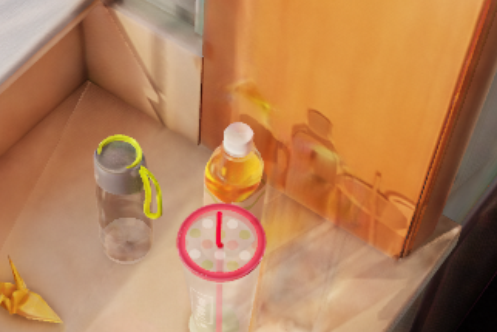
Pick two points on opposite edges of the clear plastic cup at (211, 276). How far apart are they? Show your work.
True span: about 7.7 cm
Endpoints: (185, 281), (258, 269)
Apparent span = sqrt((258 - 185)^2 + (281 - 269)^2) = 74 px
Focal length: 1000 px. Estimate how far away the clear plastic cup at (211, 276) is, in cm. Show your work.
Depth = focal length * true span / apparent span = 1000 * 7.7 / 74 = 104.1 cm
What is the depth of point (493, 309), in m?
2.054
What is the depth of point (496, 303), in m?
2.062
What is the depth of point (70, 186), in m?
1.292
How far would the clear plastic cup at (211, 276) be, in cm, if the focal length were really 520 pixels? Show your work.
Depth = focal length * true span / apparent span = 520 * 7.7 / 74 = 54.1 cm
